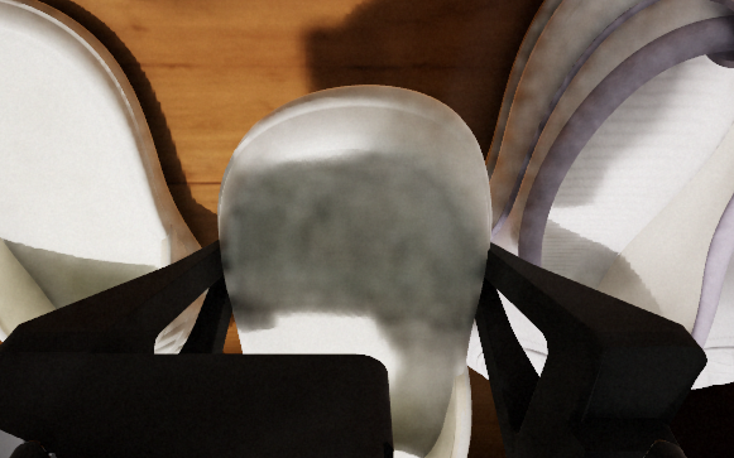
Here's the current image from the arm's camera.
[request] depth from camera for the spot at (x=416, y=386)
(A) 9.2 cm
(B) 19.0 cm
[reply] (B) 19.0 cm
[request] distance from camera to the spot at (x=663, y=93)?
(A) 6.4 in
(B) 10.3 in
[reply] (A) 6.4 in
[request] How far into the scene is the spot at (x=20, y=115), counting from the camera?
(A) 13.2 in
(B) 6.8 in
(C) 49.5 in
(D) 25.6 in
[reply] (B) 6.8 in
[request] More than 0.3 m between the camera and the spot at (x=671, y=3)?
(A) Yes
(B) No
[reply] (B) No
